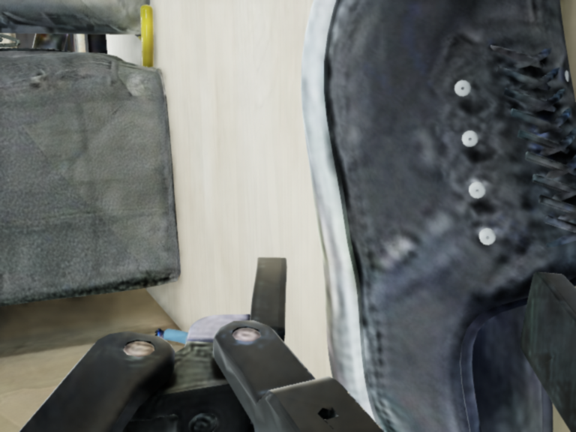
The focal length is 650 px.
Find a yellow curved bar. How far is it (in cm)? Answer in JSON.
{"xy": [147, 40], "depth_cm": 70.5}
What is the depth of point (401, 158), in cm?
20.8
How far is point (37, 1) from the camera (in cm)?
66.5
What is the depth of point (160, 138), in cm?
69.7
